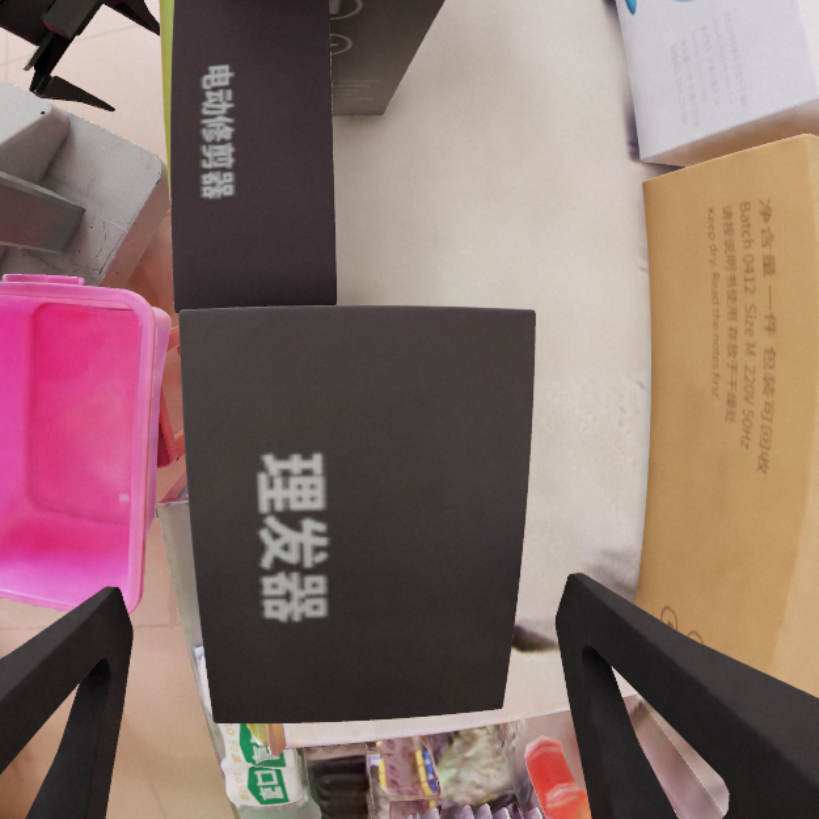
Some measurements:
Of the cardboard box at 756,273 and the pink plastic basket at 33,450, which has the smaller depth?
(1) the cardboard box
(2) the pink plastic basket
(1)
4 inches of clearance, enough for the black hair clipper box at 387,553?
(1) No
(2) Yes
(2)
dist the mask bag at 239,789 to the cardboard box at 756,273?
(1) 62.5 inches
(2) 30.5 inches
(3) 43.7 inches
(3)
